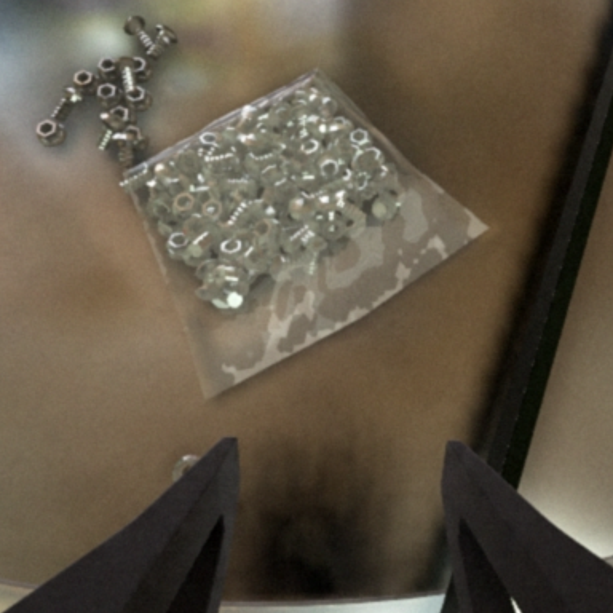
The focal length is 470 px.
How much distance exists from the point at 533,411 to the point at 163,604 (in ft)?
0.41

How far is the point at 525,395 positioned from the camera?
0.490 feet

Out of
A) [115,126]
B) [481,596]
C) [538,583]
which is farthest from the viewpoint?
[115,126]

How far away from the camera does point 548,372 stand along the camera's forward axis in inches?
5.96

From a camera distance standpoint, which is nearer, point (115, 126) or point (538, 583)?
point (538, 583)

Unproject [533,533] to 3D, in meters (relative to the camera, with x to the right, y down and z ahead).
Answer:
(0.032, 0.032, 0.066)

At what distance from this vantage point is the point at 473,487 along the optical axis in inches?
3.25

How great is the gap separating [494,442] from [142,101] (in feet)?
0.65

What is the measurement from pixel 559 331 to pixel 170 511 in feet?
0.44

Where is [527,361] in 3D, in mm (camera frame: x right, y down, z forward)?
(82, 20, 168)

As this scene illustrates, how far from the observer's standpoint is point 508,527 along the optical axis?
6.8cm

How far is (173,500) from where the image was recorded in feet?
0.25

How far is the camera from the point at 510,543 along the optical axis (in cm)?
6.8

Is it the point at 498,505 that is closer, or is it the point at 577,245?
the point at 498,505

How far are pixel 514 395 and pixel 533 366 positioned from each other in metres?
0.02

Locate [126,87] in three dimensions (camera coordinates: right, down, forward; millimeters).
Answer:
(-75, -93, 196)

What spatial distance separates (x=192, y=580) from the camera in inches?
3.54

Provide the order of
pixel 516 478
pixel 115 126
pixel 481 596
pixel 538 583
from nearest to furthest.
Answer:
pixel 538 583, pixel 481 596, pixel 516 478, pixel 115 126

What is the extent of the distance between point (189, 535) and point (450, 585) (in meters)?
0.12

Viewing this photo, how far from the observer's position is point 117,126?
19.0 cm

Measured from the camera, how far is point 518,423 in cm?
14.7

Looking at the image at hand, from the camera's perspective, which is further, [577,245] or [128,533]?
[577,245]
